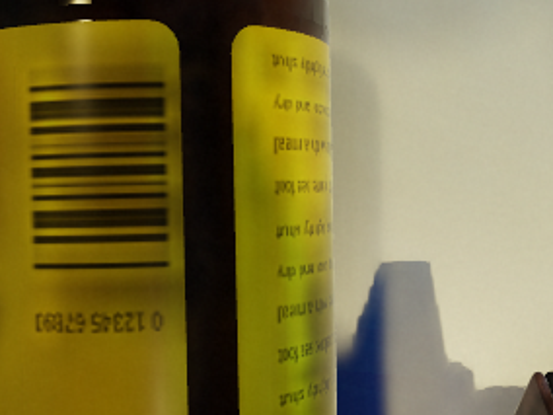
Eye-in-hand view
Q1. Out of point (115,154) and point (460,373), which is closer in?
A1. point (115,154)

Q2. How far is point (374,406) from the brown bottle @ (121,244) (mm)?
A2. about 67 millimeters

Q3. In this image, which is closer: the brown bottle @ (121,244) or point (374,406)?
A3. the brown bottle @ (121,244)

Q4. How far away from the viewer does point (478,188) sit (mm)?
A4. about 143 millimeters

